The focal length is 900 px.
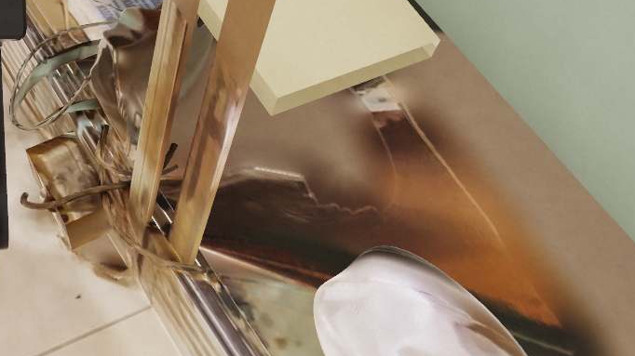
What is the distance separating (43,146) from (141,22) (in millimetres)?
227

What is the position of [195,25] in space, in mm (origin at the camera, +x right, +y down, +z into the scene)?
(-118, -148, 866)

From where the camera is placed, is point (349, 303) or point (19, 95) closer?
point (349, 303)

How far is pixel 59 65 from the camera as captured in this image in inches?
37.29

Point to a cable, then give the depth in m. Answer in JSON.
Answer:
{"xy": [33, 51], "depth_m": 0.953}

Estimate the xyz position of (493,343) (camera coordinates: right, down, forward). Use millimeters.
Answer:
(152, 144, 784)

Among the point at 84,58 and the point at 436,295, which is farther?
the point at 84,58

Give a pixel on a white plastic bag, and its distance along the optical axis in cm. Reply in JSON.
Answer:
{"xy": [396, 317], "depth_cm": 78.0}

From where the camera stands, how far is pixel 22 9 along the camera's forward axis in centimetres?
60.4

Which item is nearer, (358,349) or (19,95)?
(358,349)

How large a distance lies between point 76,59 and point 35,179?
0.137 m

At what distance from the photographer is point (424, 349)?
772mm

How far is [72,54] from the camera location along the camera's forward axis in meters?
0.959

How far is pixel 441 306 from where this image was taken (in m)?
0.785

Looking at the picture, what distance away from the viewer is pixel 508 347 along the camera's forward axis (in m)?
0.790

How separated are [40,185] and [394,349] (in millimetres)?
416

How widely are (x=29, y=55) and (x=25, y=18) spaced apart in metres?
0.361

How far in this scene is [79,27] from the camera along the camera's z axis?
987 mm

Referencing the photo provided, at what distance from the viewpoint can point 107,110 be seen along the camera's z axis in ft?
2.880
